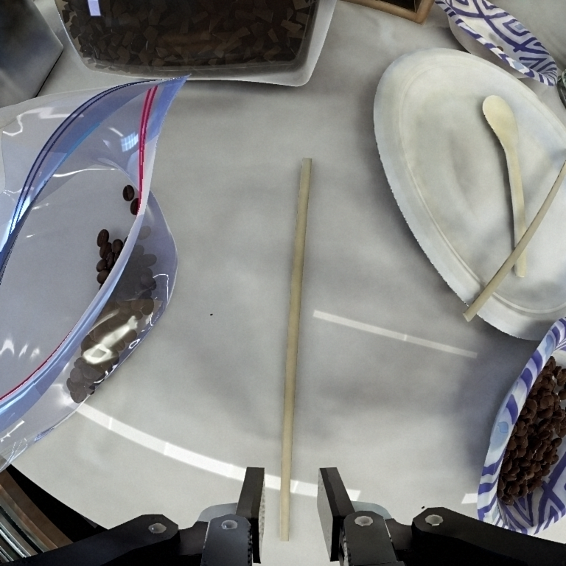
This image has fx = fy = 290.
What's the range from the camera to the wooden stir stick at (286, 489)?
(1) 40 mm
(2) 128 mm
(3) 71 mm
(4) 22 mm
(2)
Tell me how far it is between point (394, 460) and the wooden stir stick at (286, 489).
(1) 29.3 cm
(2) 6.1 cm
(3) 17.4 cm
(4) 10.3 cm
(2)
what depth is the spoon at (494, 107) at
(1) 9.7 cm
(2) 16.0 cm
(2)
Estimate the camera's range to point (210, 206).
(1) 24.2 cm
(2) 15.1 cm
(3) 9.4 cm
(2)
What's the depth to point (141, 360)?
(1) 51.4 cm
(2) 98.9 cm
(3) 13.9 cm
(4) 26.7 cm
(3)
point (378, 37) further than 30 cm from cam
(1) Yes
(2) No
(2)
